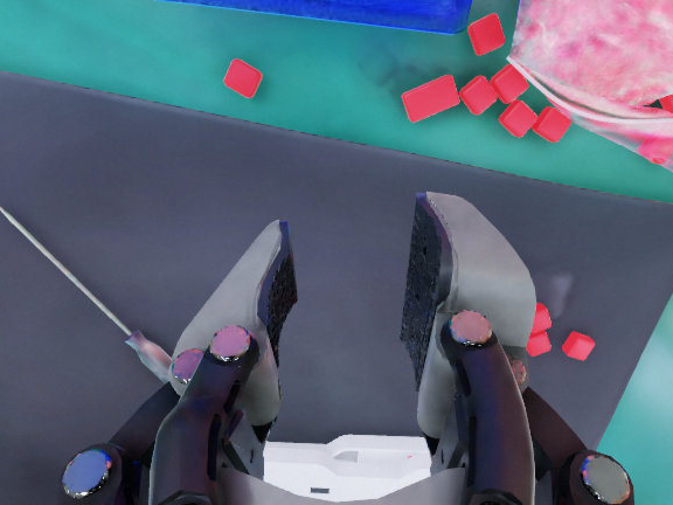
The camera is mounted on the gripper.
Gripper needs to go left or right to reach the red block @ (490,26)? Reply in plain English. Relative to the gripper, the red block @ (490,26) is on the right.
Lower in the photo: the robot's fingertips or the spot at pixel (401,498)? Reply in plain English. In the photo, the spot at pixel (401,498) appears lower than the robot's fingertips.
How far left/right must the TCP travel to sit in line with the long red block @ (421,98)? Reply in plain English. The lateral move that lines the hand up with the long red block @ (421,98) is 2.8 cm right.
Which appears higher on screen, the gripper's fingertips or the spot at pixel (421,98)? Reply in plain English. The spot at pixel (421,98) is higher in the frame.
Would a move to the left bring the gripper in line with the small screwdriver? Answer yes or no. Yes.
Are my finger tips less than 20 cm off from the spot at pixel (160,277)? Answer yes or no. Yes.
